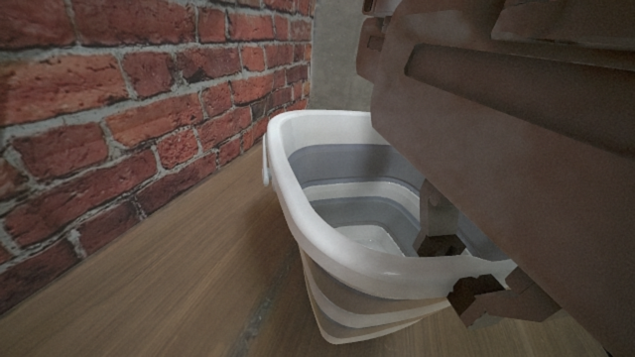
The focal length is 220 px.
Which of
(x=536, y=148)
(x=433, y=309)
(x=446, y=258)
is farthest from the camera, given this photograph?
(x=433, y=309)

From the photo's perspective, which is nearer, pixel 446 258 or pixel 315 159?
pixel 446 258

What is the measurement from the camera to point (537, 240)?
62mm

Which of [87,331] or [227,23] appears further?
[227,23]

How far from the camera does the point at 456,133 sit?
0.088 meters

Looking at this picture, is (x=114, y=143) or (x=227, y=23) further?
(x=227, y=23)

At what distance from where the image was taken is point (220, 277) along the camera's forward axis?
0.334 metres

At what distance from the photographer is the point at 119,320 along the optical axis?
0.273 m

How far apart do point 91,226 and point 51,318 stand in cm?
11.8

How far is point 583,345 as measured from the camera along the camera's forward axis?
31.7 centimetres

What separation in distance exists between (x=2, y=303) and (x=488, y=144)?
1.620ft

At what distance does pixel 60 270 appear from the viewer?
0.306m

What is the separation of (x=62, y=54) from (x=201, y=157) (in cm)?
26.3

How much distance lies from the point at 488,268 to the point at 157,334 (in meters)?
0.348

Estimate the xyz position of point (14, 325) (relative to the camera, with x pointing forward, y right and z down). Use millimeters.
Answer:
(256, -349, 170)

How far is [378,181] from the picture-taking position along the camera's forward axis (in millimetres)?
335

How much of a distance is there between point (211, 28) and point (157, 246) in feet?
1.414

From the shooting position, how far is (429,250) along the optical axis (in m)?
0.116

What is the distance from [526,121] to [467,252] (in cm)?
22.2

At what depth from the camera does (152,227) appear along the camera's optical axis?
0.393 metres

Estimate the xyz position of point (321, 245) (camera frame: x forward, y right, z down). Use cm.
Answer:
(10.6, 0.2, 3.2)

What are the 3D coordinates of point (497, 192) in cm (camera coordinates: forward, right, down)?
(7.3, 5.9, 0.5)

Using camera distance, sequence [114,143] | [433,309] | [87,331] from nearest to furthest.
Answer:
1. [433,309]
2. [87,331]
3. [114,143]
